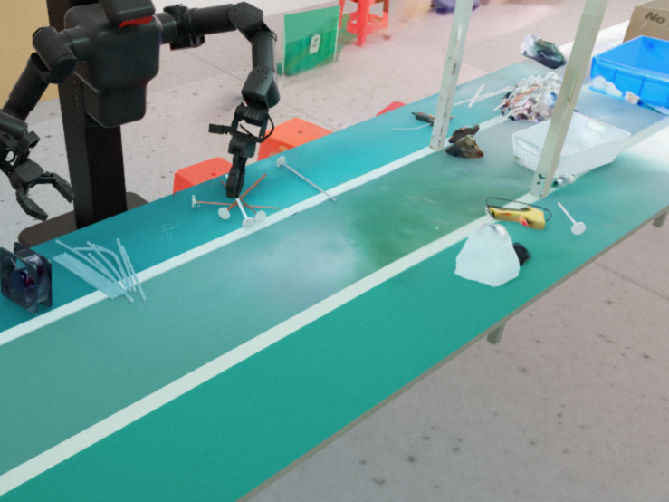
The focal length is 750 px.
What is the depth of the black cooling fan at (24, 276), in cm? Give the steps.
True size ≈ 16.9 cm
Opposite edges: (24, 246), (26, 309)
Size in pixels = √((26 − 24)² + (309 − 246)²) = 63 px
Distance = focal length × true size / size in pixels = 750 × 16.9 / 63 = 201.2 cm
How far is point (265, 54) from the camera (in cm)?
225.2
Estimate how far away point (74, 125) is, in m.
2.71
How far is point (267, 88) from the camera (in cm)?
217.2
